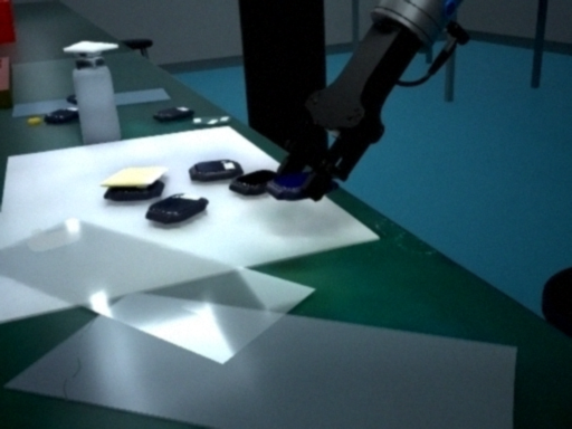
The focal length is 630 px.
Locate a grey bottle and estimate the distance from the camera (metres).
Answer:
(104, 130), 0.828 metres

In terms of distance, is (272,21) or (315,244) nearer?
(315,244)

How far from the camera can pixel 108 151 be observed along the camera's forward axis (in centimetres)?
79.1

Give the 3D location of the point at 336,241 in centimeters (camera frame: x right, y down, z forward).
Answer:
(4.1, 2.2, 51.0)

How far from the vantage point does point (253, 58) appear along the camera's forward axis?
0.936 meters

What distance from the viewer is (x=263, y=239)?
52.2cm

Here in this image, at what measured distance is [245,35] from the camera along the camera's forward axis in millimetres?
936

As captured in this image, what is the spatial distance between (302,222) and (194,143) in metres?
0.301

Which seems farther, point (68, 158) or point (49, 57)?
point (49, 57)

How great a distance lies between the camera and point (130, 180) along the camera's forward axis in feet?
2.004

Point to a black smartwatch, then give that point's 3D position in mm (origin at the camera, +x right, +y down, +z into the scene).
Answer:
(286, 190), at (0, -19, 498)

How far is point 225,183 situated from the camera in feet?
2.148

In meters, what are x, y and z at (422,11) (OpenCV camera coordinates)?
(0.105, -0.156, 0.480)

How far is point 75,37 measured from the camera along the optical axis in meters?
2.067

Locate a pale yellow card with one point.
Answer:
(135, 173)

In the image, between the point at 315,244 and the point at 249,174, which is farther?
the point at 249,174

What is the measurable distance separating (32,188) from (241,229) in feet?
0.896

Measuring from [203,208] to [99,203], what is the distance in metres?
0.119

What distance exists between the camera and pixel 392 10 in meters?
0.483

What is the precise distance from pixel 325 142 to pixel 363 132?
0.516 metres

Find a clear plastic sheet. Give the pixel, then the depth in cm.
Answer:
[194, 298], 43.4 cm
